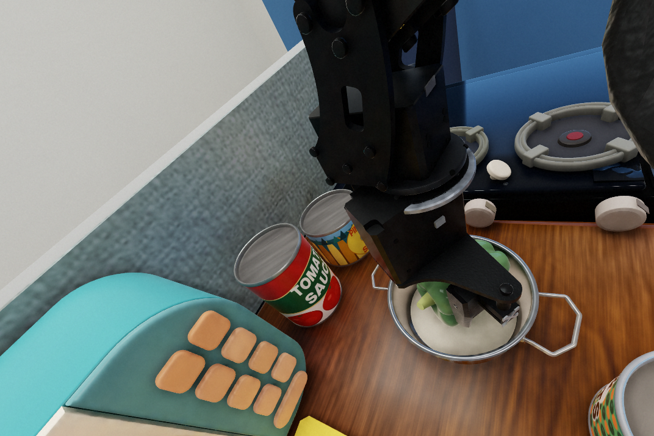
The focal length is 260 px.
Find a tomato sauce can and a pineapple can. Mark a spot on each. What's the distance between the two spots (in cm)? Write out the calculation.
Tomato sauce can: pixel (290, 290), depth: about 21.1 cm
Pineapple can: pixel (350, 251), depth: about 27.0 cm
Offset across the image: about 5.6 cm
Depth offset = 27.0 - 21.1 = 5.9 cm
Total distance = sqrt(offset across the image^2 + depth offset^2) = sqrt(5.6^2 + 5.9^2) = 8.1 cm
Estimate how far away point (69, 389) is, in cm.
10.1
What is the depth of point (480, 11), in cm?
89.3
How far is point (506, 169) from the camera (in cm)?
24.0
